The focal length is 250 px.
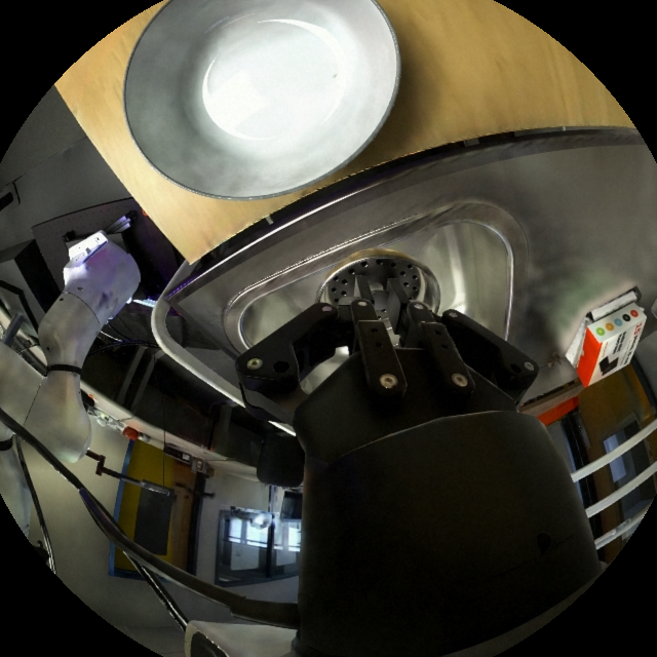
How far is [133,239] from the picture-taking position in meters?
0.382

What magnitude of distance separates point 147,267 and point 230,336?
0.932ft

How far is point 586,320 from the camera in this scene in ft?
1.090

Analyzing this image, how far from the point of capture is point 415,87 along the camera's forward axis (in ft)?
0.441

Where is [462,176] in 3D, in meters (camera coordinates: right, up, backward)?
(0.133, 0.151, -0.195)

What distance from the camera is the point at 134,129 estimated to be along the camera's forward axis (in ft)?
0.320

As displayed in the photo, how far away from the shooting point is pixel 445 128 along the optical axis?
0.160 metres

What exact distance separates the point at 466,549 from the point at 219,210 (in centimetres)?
28.4

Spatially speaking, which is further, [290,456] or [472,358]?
[290,456]

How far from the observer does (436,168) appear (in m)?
0.193

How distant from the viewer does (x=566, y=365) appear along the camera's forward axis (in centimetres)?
43.1

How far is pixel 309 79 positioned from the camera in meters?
0.125

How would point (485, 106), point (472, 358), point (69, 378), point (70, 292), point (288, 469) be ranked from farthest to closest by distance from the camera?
point (288, 469)
point (70, 292)
point (69, 378)
point (485, 106)
point (472, 358)

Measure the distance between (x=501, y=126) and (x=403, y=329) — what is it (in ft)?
0.749

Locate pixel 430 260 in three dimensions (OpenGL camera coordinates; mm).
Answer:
(193, 129, -441)

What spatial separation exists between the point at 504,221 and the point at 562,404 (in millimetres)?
1300

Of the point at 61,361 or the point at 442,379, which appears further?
the point at 61,361
